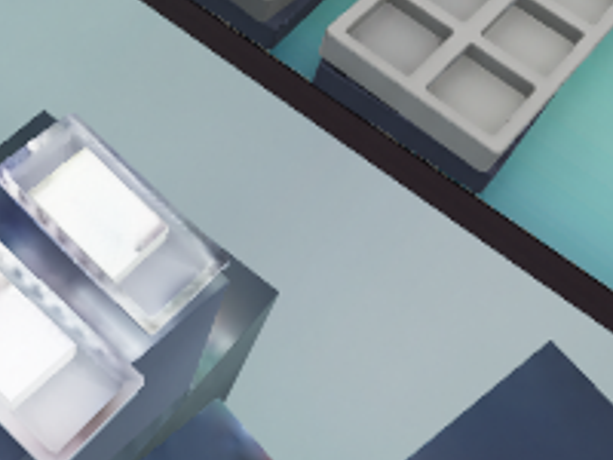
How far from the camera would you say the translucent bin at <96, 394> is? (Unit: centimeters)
59.0

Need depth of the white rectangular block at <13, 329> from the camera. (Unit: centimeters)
57.5

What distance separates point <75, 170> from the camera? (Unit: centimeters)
65.2

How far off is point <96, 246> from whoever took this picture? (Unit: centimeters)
62.4

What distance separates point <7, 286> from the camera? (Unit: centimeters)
59.0

